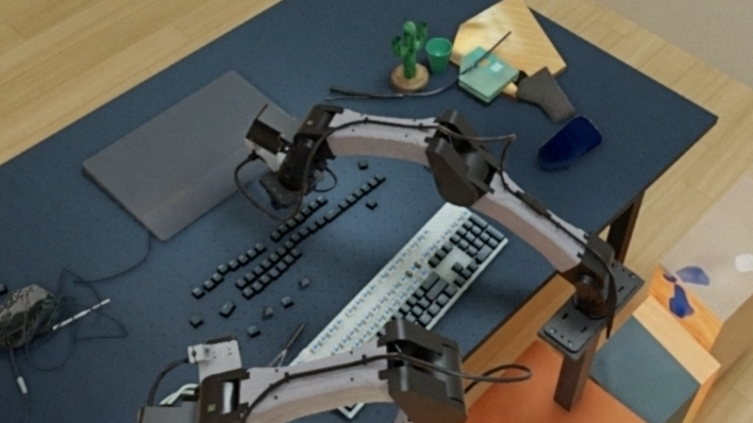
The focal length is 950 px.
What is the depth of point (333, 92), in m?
1.95
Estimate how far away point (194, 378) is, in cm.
152.8
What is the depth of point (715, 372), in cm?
205.6
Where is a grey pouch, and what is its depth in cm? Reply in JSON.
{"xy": [547, 90], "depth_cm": 194.7}
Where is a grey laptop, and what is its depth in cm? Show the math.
Position in the image: (174, 185)
Endpoints: (121, 204), (270, 100)
Size in pixels = √((270 - 121)² + (204 - 100)²) = 182 px
Actual size ≈ 35.3 cm
Distance from the camera = focal length · actual size / size in pixels = 950 · 35.3 / 182 = 184.3 cm
